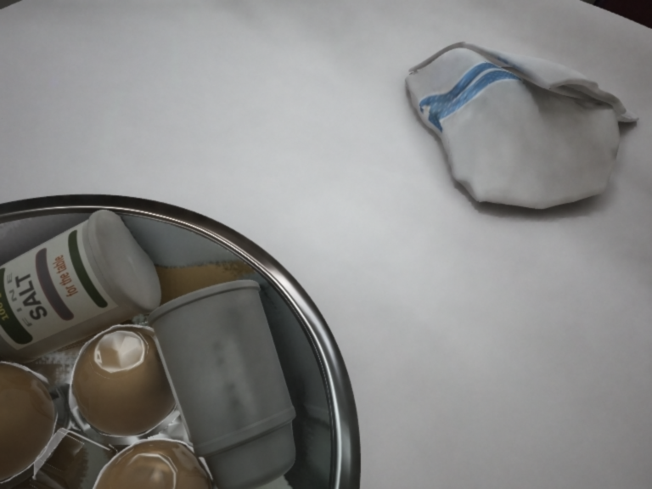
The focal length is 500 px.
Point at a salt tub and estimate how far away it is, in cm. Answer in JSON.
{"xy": [49, 295], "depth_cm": 17.5}
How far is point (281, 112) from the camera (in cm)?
37.8
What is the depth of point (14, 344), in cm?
18.1
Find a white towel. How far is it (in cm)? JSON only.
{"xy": [488, 142], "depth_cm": 34.0}
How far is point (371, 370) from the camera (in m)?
0.26
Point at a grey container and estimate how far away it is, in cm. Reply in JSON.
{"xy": [232, 413], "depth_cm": 16.6}
